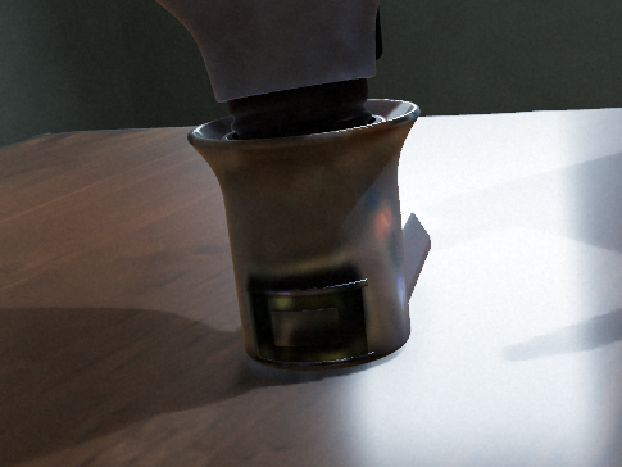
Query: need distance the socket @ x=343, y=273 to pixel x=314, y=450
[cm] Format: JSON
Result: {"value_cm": 3.8}
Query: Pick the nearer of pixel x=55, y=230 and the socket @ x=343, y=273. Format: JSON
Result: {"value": "socket @ x=343, y=273"}
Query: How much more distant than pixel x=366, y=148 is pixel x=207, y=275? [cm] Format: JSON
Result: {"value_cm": 8.7}
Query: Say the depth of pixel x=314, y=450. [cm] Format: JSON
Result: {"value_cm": 17.9}
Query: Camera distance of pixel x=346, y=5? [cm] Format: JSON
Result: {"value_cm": 20.0}
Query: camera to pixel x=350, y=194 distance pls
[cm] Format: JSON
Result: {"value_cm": 20.3}
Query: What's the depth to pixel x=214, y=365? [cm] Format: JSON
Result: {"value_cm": 22.2}
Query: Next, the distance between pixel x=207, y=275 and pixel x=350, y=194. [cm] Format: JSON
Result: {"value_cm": 9.1}
